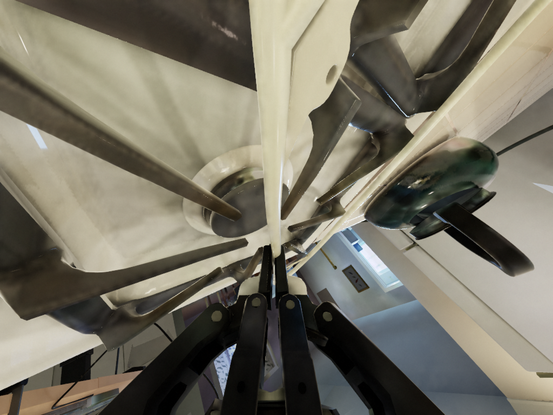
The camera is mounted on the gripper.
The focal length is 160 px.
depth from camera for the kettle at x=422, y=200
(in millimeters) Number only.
259

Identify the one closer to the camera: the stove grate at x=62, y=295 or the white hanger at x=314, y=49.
white hanger

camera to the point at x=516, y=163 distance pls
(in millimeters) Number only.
560

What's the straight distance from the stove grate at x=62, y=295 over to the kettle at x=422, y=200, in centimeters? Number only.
38.0

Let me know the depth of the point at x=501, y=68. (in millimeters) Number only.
166

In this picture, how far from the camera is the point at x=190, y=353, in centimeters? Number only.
6.7

